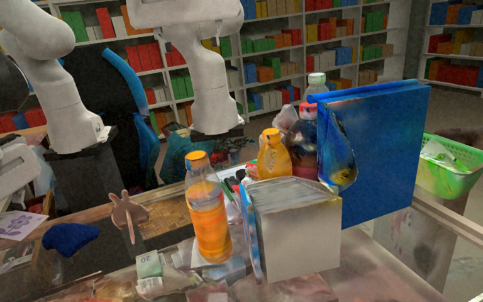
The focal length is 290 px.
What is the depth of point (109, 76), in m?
1.573
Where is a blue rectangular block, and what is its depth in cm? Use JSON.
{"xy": [387, 163], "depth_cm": 53.2}
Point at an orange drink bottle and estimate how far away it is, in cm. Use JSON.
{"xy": [199, 186], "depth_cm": 45.0}
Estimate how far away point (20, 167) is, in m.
0.519
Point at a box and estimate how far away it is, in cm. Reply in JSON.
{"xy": [284, 207], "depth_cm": 42.0}
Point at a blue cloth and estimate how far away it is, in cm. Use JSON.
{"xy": [73, 234], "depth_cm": 60.1}
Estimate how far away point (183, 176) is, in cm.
172.7
